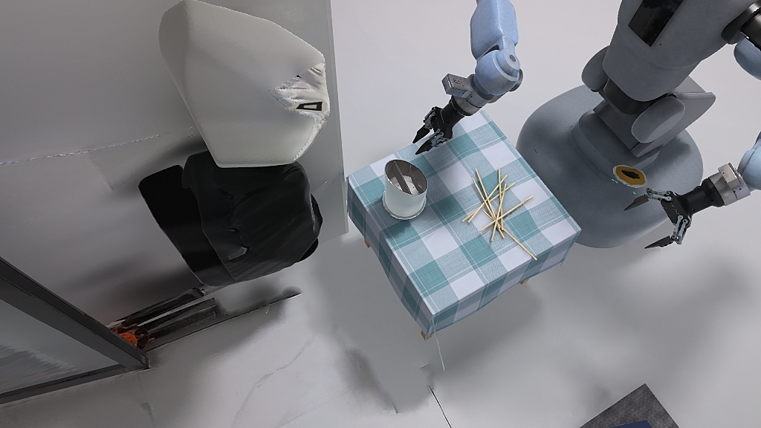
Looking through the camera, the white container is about one hundred fifty-five centimetres away.
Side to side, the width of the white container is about eleven centimetres.
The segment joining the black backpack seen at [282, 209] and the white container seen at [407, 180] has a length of thirty-nine centimetres.
